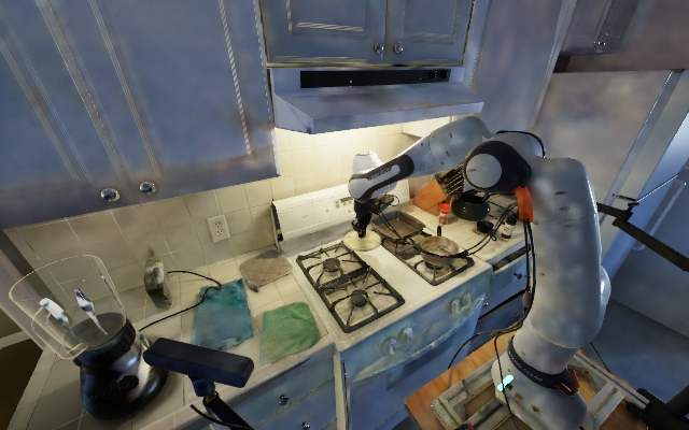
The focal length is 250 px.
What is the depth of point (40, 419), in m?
0.625
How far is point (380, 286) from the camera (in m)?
1.035
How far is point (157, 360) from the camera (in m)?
0.400
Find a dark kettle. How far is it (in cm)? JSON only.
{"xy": [466, 205], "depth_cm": 140.1}
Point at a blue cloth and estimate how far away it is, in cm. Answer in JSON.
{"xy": [224, 318], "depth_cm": 86.9}
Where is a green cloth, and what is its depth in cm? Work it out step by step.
Location: (299, 323)
Edge pixels: (261, 339), (315, 322)
Span in pixels = sqrt((315 - 261)^2 + (339 - 322)^2) = 57 px
Actual span ≈ 17.5 cm
Distance from the camera = focal length * actual span / span in pixels = 250 * 17.5 / 57 = 76.8 cm
